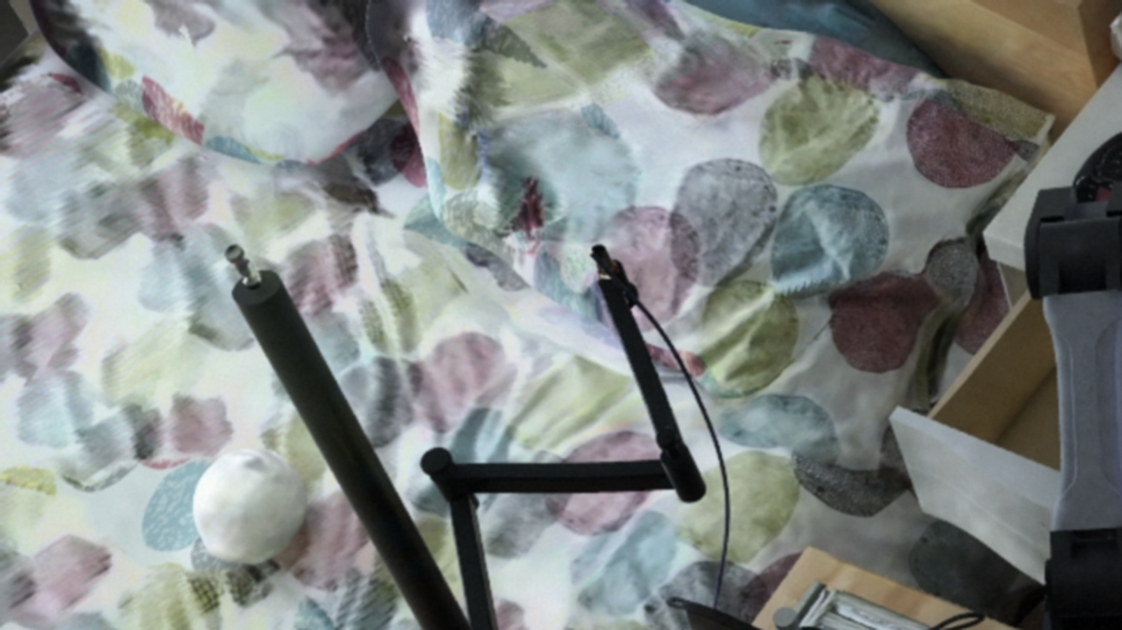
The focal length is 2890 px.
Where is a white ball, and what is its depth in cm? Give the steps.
Position in the image: (269, 492)
Edges: (193, 507), (307, 507)
Span in the image = 307 - 193 = 114 px
Physical span ≈ 12.1 cm
Distance = focal length · physical span / span in the image = 2890 · 12.1 / 114 = 306.7 cm
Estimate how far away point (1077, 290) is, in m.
2.360
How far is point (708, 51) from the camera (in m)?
3.081
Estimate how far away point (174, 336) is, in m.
3.408
